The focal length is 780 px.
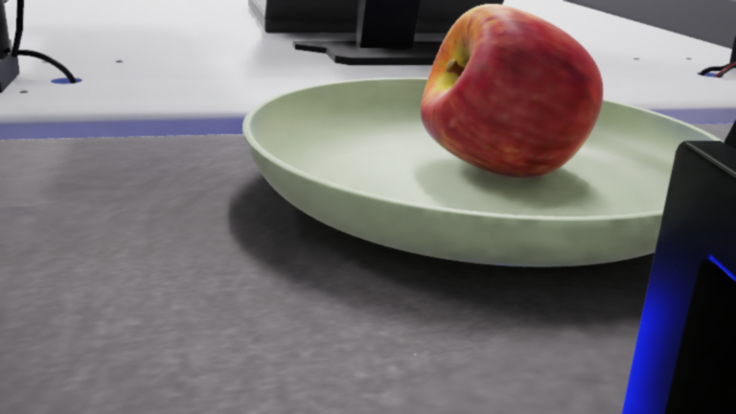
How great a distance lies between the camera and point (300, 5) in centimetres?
68.6

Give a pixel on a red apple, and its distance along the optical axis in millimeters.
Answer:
(521, 126), 303 millimeters

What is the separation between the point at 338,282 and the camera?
24.5cm

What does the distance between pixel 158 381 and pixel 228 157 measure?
18.4cm

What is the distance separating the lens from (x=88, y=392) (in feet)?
0.61

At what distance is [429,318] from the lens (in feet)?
0.74

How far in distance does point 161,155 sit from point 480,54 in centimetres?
15.5

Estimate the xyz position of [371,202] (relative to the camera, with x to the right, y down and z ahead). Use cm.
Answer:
(0.1, -0.1, 23.6)

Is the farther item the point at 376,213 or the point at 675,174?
the point at 376,213

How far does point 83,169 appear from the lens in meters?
0.34

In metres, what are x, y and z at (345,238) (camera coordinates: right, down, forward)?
(-0.008, 0.011, 0.278)

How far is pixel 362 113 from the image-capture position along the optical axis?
0.39m

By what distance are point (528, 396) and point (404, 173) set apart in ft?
0.51

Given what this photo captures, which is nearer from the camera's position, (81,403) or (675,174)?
(675,174)

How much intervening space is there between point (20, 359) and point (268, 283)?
0.244ft

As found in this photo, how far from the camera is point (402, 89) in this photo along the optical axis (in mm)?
399

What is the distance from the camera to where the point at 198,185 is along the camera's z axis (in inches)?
12.78

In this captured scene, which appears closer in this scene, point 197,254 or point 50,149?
point 197,254
